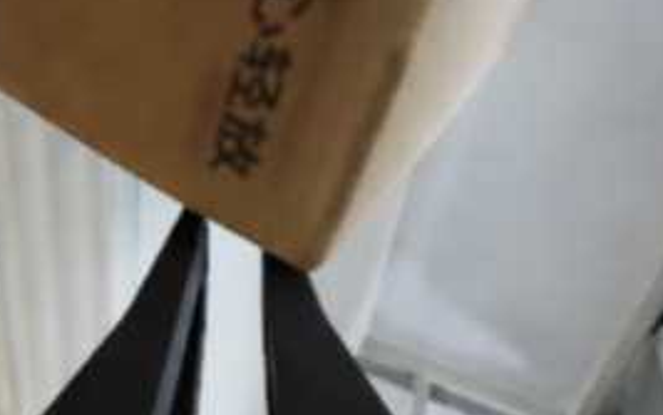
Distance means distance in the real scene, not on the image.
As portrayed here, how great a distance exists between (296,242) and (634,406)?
0.76 metres

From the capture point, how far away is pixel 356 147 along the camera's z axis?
7.6cm

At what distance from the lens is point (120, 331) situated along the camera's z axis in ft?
0.26

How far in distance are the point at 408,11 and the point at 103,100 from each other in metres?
0.05

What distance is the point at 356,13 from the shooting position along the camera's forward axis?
0.225 ft

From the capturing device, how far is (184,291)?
8.6 cm

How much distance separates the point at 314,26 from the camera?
71mm

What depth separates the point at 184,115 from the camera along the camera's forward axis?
0.268ft

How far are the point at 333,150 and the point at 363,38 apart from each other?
1.5cm

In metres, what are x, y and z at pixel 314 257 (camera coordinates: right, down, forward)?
(-0.003, 0.007, 0.085)

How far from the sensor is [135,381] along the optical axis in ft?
0.23

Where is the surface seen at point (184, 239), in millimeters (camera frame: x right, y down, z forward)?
(-25, 5, 97)

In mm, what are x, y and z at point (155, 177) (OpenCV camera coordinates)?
(-28, -5, 88)

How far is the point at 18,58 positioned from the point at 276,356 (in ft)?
0.21

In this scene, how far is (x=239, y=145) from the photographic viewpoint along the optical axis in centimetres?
8.1

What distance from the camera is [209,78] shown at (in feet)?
0.26
